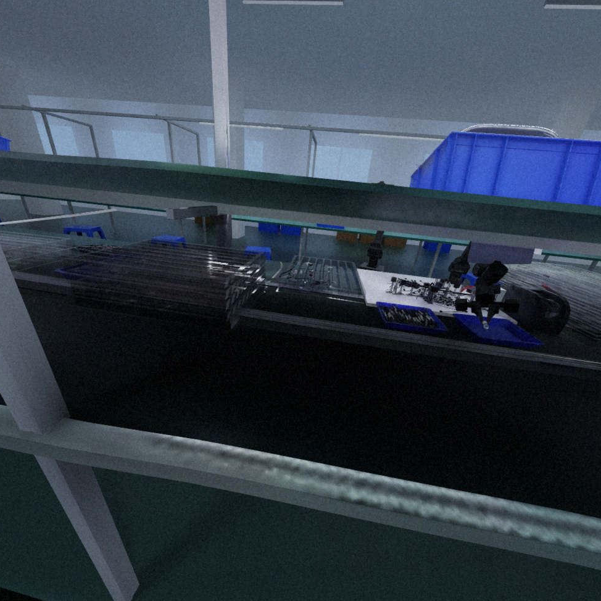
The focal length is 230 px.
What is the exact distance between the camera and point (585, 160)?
552mm

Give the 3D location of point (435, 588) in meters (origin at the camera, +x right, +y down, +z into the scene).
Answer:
(0.452, 0.961, 0.808)

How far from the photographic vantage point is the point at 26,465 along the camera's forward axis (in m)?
1.004

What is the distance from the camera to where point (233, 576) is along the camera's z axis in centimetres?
78.5

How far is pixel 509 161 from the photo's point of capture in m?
0.569

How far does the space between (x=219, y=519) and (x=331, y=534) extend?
433mm

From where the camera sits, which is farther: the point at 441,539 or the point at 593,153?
the point at 441,539

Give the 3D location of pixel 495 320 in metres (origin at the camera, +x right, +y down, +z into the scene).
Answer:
(0.782, 0.074, 0.936)

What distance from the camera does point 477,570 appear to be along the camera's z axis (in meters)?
0.856

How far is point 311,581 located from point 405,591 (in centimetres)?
31.4

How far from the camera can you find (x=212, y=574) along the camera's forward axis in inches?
30.92

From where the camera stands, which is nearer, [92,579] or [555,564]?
[92,579]

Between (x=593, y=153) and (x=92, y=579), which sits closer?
(x=593, y=153)

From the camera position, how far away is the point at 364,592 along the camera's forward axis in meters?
0.783

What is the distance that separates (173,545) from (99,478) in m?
0.441

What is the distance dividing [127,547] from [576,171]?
5.714 ft

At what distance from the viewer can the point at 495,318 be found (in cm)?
93.8
